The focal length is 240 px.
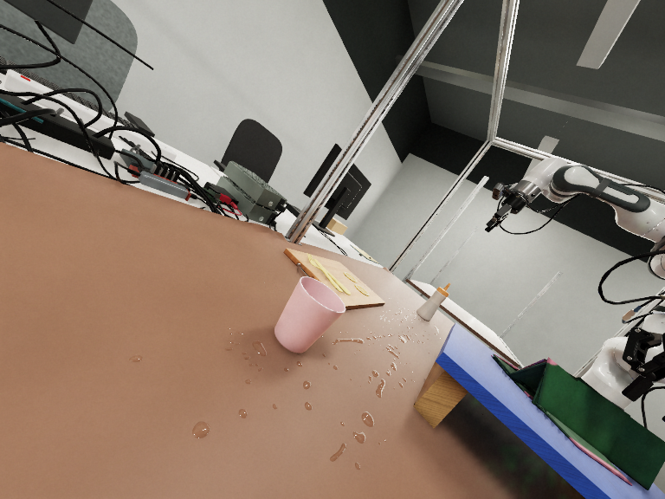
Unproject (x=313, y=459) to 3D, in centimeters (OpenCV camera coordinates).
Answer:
(-1.8, 18.9, 21.7)

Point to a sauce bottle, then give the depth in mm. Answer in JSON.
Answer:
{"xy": [428, 314], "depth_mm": 1070}

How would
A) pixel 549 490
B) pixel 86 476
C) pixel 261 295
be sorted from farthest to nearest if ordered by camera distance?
pixel 549 490
pixel 261 295
pixel 86 476

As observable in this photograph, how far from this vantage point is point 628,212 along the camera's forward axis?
77.8 cm

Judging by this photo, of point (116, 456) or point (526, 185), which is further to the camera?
point (526, 185)

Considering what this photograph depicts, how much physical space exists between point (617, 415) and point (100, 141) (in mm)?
1105

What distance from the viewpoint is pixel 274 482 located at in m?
0.184

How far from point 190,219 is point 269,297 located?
244 mm

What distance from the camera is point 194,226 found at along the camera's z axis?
0.477 m

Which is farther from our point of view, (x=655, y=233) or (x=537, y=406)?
(x=655, y=233)

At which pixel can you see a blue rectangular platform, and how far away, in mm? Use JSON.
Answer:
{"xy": [588, 476], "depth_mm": 284}

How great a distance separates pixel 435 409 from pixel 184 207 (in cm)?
61.5

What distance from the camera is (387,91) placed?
0.745 metres

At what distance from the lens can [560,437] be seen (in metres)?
0.357

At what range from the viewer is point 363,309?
2.215ft

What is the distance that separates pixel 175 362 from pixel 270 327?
140 mm

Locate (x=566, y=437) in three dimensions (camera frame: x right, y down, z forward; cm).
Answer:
(36.8, 29.6, 37.8)

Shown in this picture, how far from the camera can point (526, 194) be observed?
3.117 feet

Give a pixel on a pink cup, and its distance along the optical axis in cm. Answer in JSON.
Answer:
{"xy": [310, 320], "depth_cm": 30.7}

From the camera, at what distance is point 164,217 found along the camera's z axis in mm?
434
